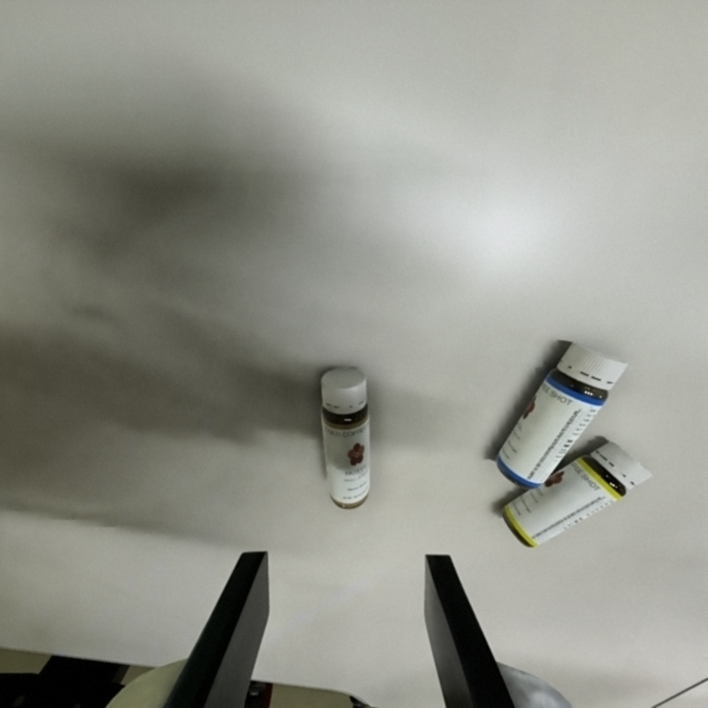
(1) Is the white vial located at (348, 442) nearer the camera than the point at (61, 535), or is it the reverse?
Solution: the white vial located at (348, 442)
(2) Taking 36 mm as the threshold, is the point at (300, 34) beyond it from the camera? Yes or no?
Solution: yes
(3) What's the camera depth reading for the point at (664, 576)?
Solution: 212 mm
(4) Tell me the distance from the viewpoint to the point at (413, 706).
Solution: 317 mm
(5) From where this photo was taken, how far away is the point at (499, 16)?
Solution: 88 mm
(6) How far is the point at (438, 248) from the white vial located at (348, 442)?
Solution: 98 mm
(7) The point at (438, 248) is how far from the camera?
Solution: 116 mm
